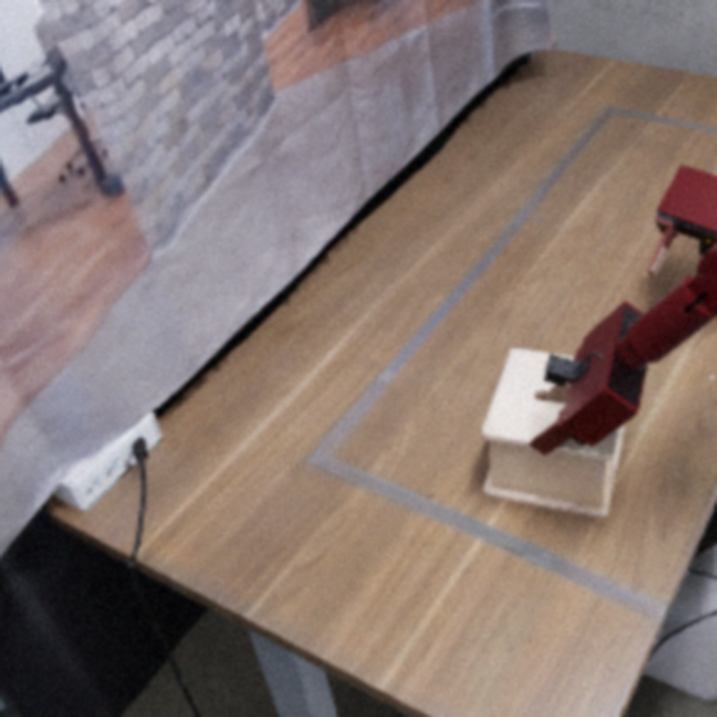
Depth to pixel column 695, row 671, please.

1.71 m

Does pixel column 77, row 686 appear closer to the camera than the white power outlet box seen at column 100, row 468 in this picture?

no

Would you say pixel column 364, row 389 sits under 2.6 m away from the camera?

yes

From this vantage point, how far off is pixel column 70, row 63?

0.97 m

